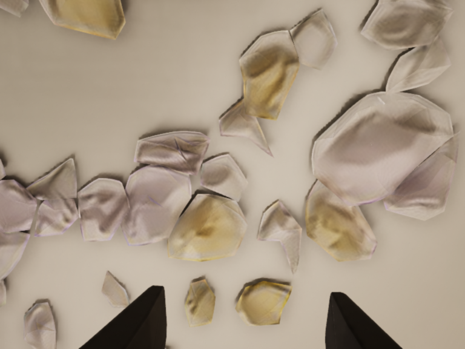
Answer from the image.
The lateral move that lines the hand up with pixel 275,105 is 1 centimeter right.
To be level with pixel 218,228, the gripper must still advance 10 centimeters.
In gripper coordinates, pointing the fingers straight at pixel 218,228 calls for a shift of 1 centimeter left and 4 centimeters down.
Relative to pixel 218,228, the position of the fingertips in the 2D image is lower.
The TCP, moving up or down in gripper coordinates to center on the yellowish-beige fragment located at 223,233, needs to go 5 centimeters down.
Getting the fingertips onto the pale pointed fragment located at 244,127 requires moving 0 centimeters left, 0 centimeters up and 11 centimeters forward.
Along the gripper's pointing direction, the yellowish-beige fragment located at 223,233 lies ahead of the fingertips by 10 centimeters.
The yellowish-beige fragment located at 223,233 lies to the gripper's left.
